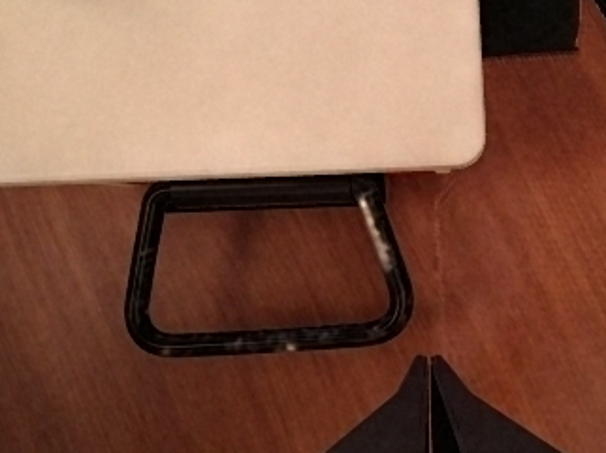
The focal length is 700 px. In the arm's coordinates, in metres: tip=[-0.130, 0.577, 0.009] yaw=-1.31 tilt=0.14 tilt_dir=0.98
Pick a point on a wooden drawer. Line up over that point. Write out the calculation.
Wooden drawer: at (350, 188)
Going straight down, the gripper lands at: (441, 324)
Offset right in the image ≈ -0.028 m
Offset up in the image ≈ 0.050 m
Image right, in the arm's axes = (cos(yaw), sin(yaw)) = (cos(-1.31), sin(-1.31)) = (0.258, -0.966)
Image up, in the arm's axes = (-sin(yaw), cos(yaw)) = (0.966, 0.258)
Move = offset right * image right + offset up * image up = -0.028 * (0.258, -0.966) + 0.050 * (0.966, 0.258) = (0.041, 0.040) m
Target = tip + move = (-0.130, 0.577) + (0.041, 0.040) = (-0.089, 0.617) m
Length of the move = sqrt(0.041^2 + 0.040^2) = 0.057 m
Lined up before moving (within 0.02 m)? 0.057 >= 0.02, so no
